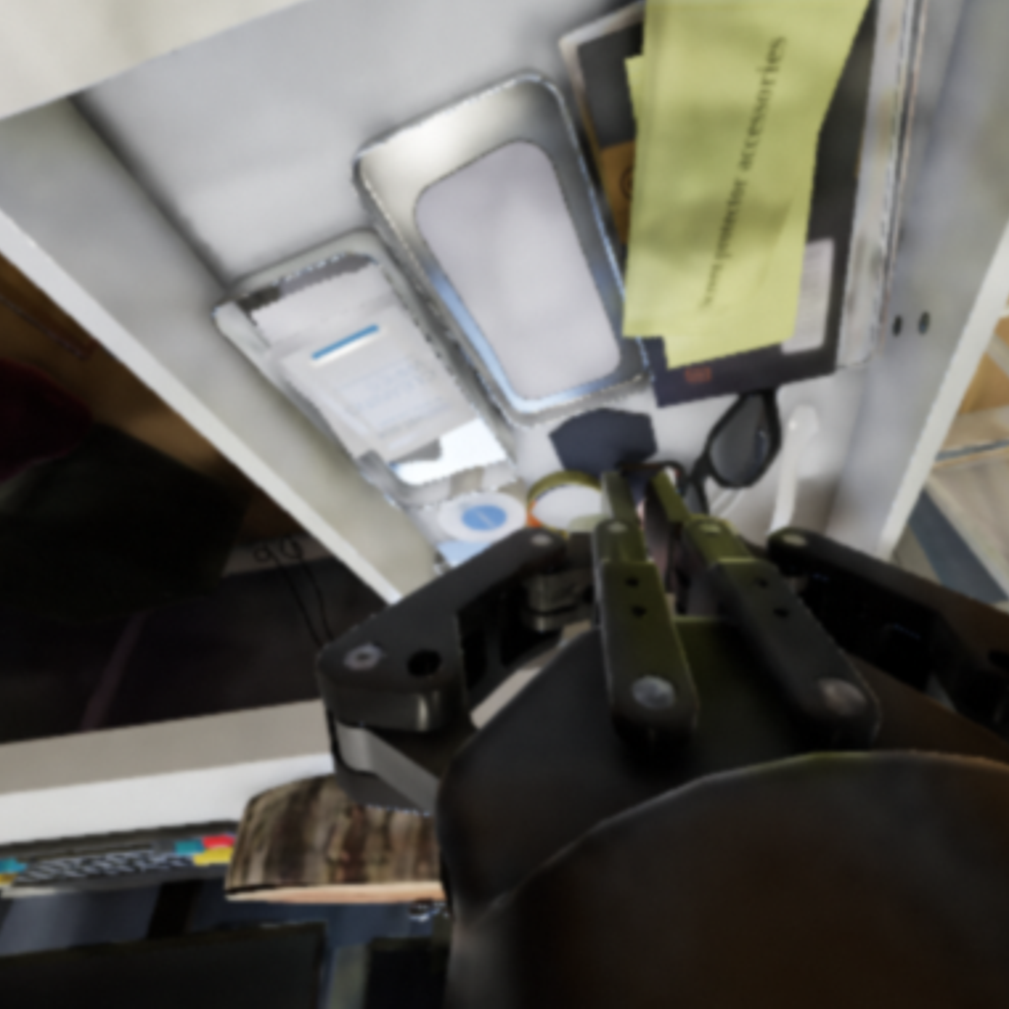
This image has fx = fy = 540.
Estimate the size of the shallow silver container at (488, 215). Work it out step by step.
Physical size ≈ 15.5 cm
Opposite edges: (444, 103), (550, 422)
Size in pixels = √((550 - 444)² + (422 - 103)²) = 336 px
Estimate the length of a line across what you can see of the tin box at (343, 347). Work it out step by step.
Physical size ≈ 15.8 cm
Opposite edges: (281, 257), (450, 500)
Size in pixels = √((450 - 281)² + (500 - 257)²) = 296 px
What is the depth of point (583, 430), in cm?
31.5
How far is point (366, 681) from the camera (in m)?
0.081
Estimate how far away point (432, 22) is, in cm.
17.2
